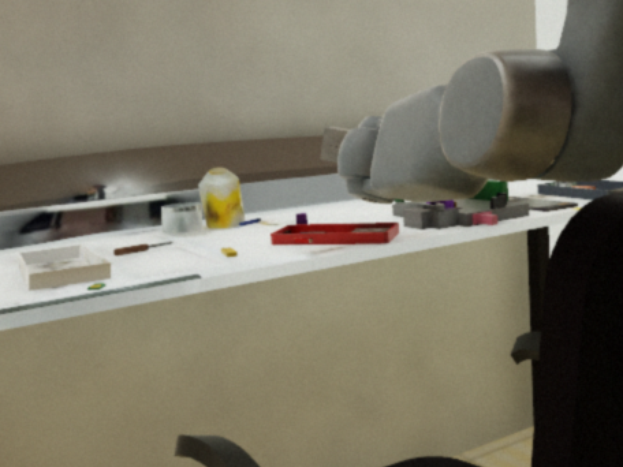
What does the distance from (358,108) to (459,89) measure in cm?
115.1

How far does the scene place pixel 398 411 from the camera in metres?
1.825

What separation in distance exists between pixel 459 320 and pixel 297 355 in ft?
1.527

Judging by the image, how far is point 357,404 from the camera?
176.2 cm

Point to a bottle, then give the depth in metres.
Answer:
(222, 212), 1.262 metres

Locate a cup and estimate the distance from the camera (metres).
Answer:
(187, 221), 1.249 metres

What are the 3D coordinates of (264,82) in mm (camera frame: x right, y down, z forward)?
(-98, -315, 1557)

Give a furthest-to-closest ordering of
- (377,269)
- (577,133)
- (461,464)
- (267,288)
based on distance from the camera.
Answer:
(377,269), (267,288), (461,464), (577,133)

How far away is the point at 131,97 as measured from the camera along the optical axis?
142.7 centimetres

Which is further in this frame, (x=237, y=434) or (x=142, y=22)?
(x=237, y=434)

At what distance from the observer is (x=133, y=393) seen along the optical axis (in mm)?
1494

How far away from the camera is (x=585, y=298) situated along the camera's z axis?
0.570 metres

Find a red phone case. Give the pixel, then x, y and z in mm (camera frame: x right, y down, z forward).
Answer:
[331, 230], at (30, -5, 1126)

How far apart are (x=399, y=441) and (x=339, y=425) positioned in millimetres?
187

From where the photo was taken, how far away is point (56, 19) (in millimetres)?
1346

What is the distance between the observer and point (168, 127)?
1.468m

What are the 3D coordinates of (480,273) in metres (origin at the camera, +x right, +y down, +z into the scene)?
(0.431, 0.103, 1.909)

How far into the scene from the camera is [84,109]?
1387 mm

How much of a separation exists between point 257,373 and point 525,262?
31.65 inches

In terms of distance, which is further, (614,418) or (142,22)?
(142,22)
